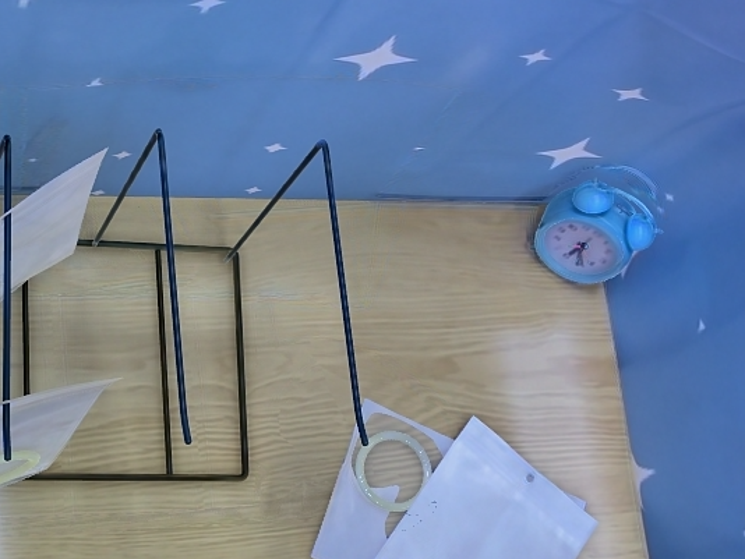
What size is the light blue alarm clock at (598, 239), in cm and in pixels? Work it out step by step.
Physical size: about 9.5 cm
Edge pixels: (557, 195), (625, 267)
Apparent size = sqrt((625 - 557)^2 + (267 - 195)^2) = 99 px
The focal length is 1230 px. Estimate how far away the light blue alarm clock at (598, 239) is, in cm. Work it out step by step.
Depth = focal length * physical size / apparent size = 1230 * 9.5 / 99 = 118.0 cm
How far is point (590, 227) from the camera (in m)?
1.184
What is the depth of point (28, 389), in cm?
105.2
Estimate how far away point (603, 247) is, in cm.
119.6
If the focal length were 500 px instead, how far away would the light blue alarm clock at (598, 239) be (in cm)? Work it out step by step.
Depth = focal length * physical size / apparent size = 500 * 9.5 / 99 = 48.0 cm
